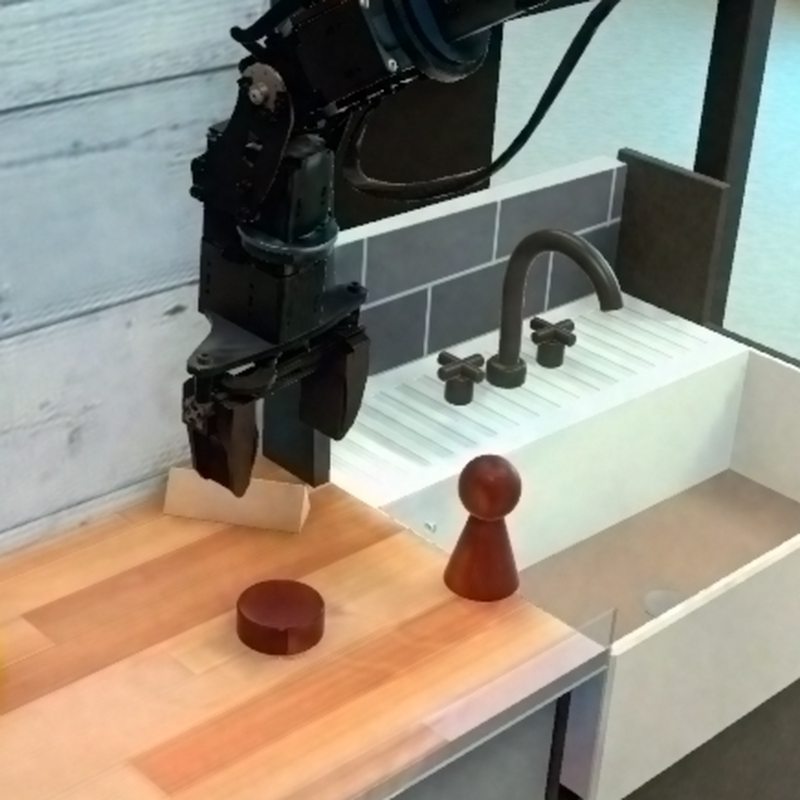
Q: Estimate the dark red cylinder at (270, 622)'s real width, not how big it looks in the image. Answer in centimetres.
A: 4.1
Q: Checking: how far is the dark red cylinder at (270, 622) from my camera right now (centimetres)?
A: 77.2
